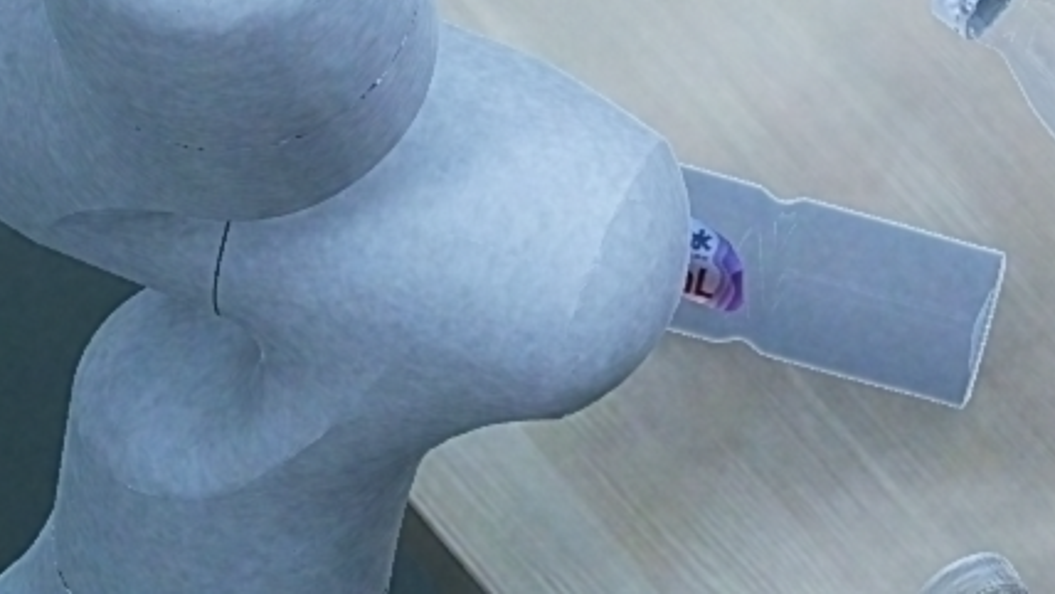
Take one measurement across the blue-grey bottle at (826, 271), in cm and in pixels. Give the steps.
Actual size ~ 5.6 cm
Edges: (802, 364), (843, 210)
Size in pixels = sqrt((843 - 802)**2 + (364 - 210)**2) = 159 px
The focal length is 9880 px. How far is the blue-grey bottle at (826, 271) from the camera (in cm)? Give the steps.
Depth = focal length * actual size / size in pixels = 9880 * 5.6 / 159 = 348.0 cm
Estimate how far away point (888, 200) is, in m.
3.544
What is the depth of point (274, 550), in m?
3.099
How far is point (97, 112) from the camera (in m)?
2.867
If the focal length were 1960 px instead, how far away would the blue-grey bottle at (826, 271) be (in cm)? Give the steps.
Depth = focal length * actual size / size in pixels = 1960 * 5.6 / 159 = 69.0 cm
